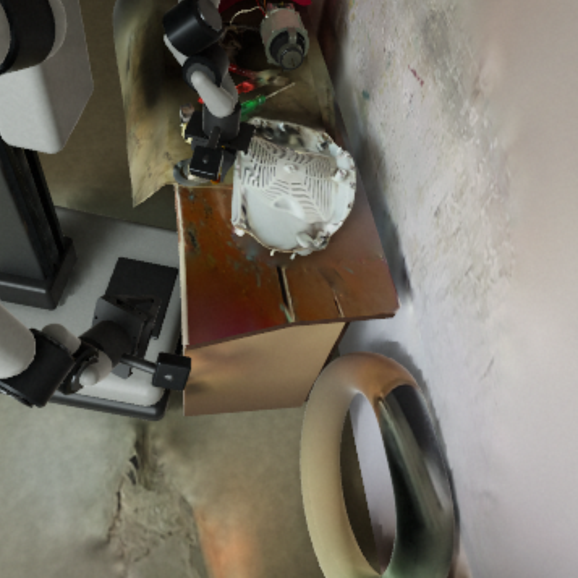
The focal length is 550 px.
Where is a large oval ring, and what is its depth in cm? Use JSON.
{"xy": [418, 548], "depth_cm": 84.7}
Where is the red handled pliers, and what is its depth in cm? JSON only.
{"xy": [248, 85], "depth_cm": 120.6}
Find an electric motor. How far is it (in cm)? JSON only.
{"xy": [292, 51], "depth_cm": 120.2}
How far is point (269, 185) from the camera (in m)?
1.014
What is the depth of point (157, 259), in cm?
136.1
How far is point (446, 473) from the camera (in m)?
0.894
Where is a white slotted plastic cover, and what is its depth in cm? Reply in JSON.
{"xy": [277, 177], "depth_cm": 102.1}
